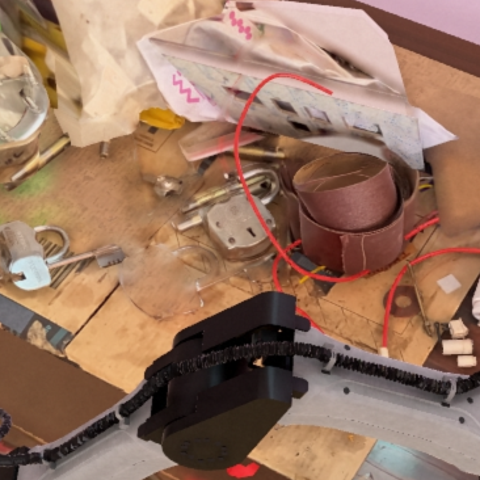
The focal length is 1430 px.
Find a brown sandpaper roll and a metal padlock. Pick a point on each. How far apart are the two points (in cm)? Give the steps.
Brown sandpaper roll: at (349, 197), depth ≈ 145.6 cm
Metal padlock: at (9, 248), depth ≈ 156.9 cm
Difference in the image plane ≈ 36.6 cm
Depth difference = 156.9 − 145.6 = 11.3 cm
Total distance = √(difference in the image plane² + depth difference²) = √(36.6² + 11.3²) = 38.3 cm
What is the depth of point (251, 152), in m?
1.64
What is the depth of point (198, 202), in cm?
159.3
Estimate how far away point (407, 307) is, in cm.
149.2
